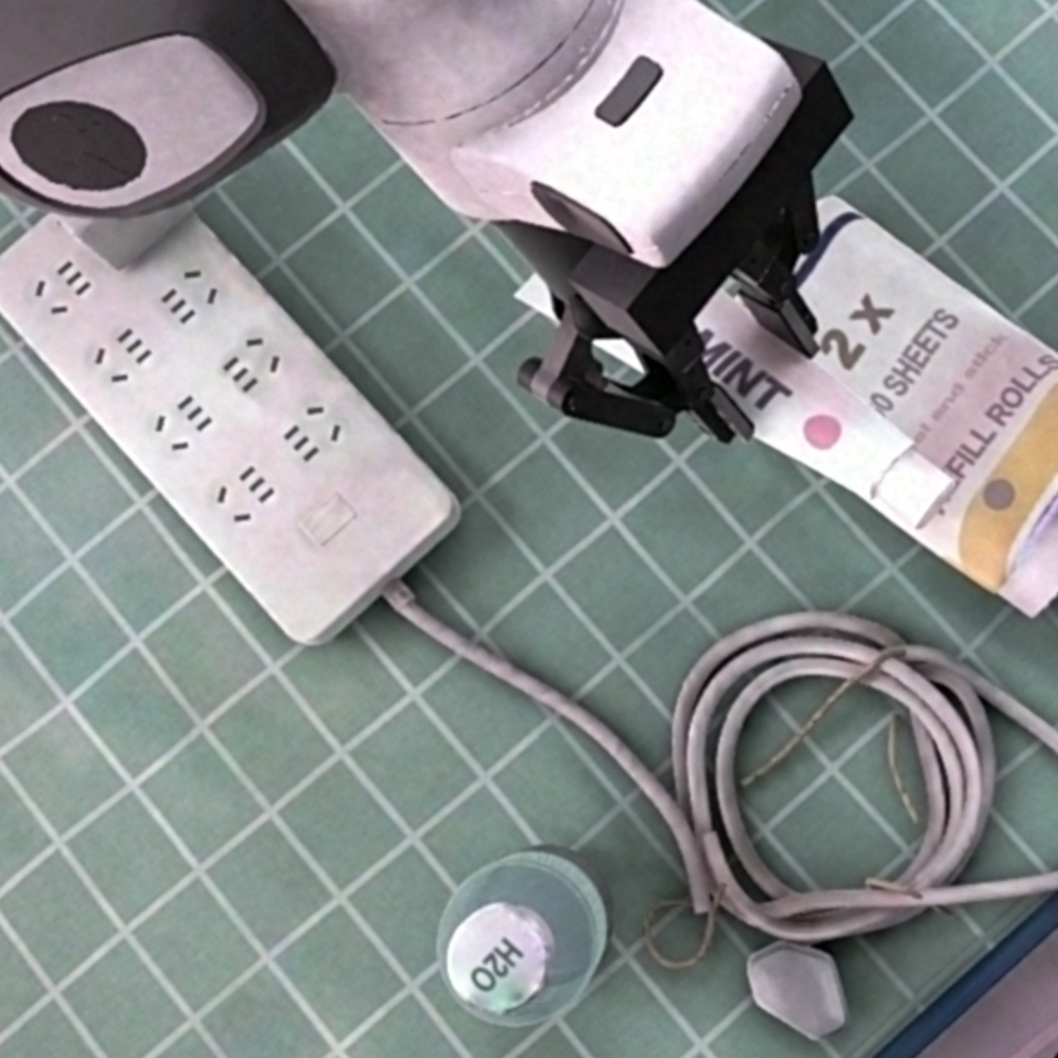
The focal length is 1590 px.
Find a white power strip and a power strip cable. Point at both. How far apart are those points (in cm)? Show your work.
White power strip: at (169, 373), depth: about 68.5 cm
Power strip cable: at (667, 806), depth: about 65.5 cm
Gap across the image: about 28.1 cm
Depth gap = 68.5 - 65.5 = 3.0 cm
Total distance = sqrt(gap across the image^2 + depth gap^2) = sqrt(28.1^2 + 3.0^2) = 28.3 cm
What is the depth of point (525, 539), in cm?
69.6
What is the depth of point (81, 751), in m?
0.687
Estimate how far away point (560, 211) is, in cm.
43.4
